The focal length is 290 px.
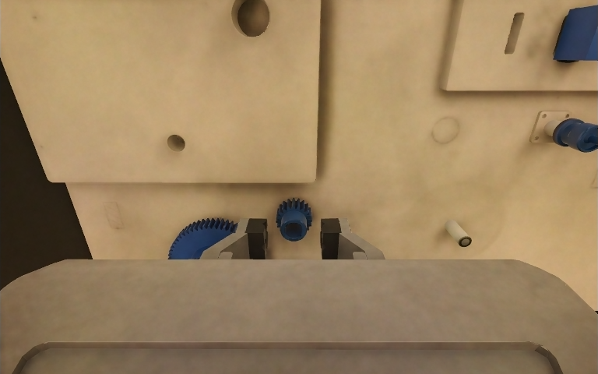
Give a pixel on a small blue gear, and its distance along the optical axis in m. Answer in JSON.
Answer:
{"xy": [300, 222], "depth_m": 0.167}

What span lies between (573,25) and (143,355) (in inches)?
8.29

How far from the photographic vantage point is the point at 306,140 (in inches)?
6.08

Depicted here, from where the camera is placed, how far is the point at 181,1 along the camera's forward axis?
129mm

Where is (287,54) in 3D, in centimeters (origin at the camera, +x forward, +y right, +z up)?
(13.7, -0.5, 6.2)

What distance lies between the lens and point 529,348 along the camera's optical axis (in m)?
0.084

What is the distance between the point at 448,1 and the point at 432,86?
0.038 meters

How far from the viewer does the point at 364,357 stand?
0.082m

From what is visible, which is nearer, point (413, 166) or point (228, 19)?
point (228, 19)

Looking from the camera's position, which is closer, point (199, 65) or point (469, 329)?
point (469, 329)

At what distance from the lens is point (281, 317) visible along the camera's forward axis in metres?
0.091

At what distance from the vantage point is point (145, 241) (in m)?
0.198

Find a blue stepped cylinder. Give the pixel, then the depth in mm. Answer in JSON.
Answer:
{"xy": [581, 132], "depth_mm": 140}

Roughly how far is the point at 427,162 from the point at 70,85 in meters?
0.193

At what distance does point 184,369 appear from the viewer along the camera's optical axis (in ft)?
0.258

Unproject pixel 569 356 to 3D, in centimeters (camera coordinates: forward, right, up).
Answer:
(7.9, 7.3, -4.6)

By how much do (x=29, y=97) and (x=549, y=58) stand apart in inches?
10.04

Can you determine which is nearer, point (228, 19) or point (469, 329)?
point (469, 329)

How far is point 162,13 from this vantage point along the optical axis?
0.131 metres
